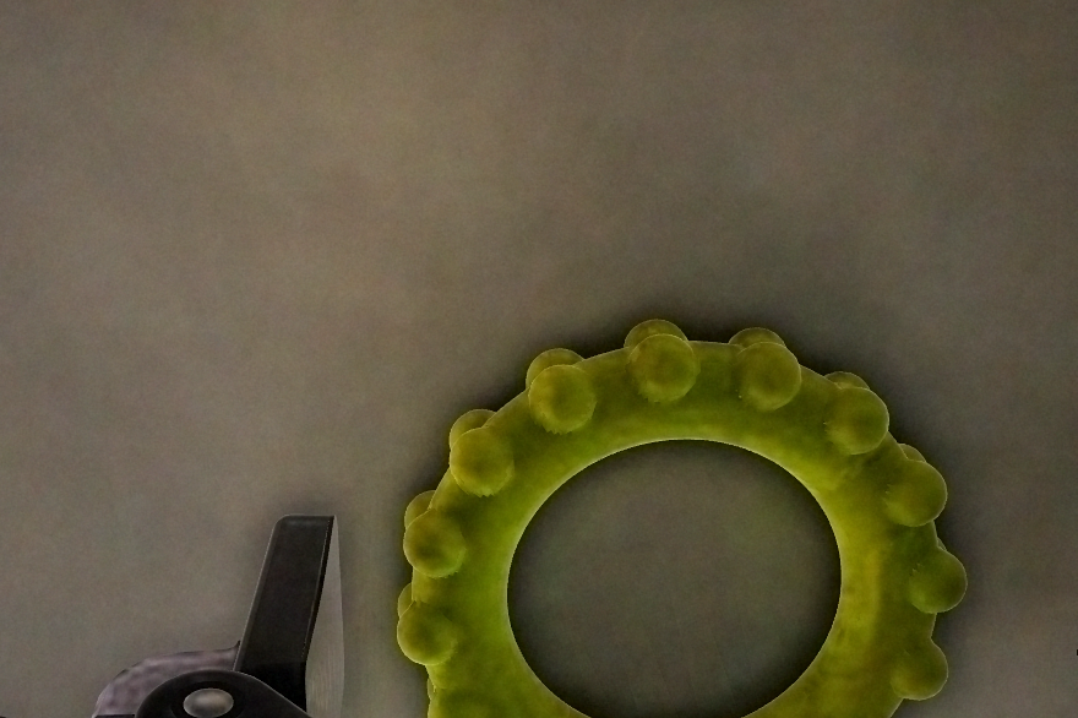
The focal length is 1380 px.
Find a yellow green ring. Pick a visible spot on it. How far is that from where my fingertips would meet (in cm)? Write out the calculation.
Where the fingertips would meet: at (694, 537), depth ≈ 17.1 cm
Yellow green ring: at (898, 510), depth ≈ 15.8 cm
Ahead = object depth − fingertip depth = 15.8 − 17.1 = -1.3 cm
Right of the fingertips ≈ 2.1 cm
Down from the fingertips ≈ -0.5 cm
Total distance = √(ahead² + right² + down²) = √((-1.3)² + 2.1² + (-0.5)²) = 2.5 cm
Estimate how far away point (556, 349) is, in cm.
16.1
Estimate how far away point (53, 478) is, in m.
0.169
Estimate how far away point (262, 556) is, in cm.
17.3
